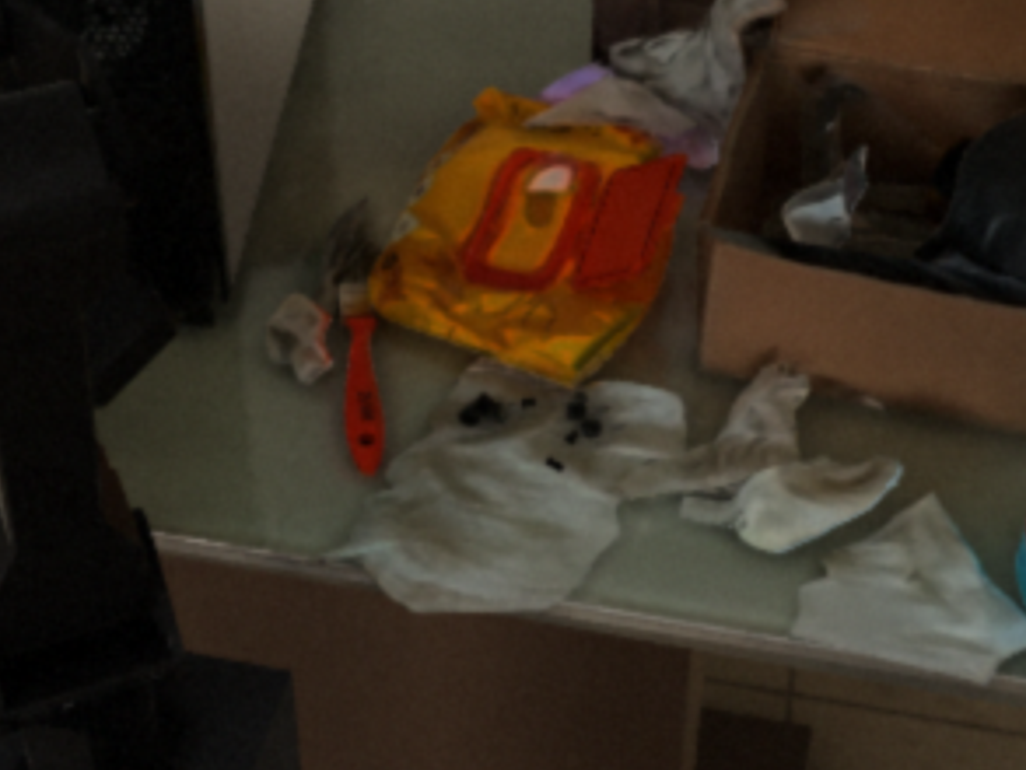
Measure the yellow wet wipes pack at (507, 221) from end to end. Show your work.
Actual size ≈ 16.0 cm
Edges: (416, 187), (661, 280)
Size in pixels = sqrt((661 - 416)^2 + (280 - 187)^2) = 262 px
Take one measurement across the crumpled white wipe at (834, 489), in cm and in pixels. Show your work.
Actual size ≈ 9.4 cm
Edges: (729, 526), (902, 466)
Size in pixels = sqrt((902 - 729)^2 + (526 - 466)^2) = 183 px
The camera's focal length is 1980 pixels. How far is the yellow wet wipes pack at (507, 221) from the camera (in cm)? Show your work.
Depth = focal length * actual size / size in pixels = 1980 * 16.0 / 262 = 120.9 cm
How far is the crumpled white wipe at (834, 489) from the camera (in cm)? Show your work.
Depth = focal length * actual size / size in pixels = 1980 * 9.4 / 183 = 101.7 cm
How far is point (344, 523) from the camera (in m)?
1.032
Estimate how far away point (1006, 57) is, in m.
1.195
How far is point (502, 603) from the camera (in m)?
0.983
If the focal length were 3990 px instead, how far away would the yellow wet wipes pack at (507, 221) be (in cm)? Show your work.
Depth = focal length * actual size / size in pixels = 3990 * 16.0 / 262 = 243.7 cm
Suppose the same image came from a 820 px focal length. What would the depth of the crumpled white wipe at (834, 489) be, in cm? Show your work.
Depth = focal length * actual size / size in pixels = 820 * 9.4 / 183 = 42.1 cm
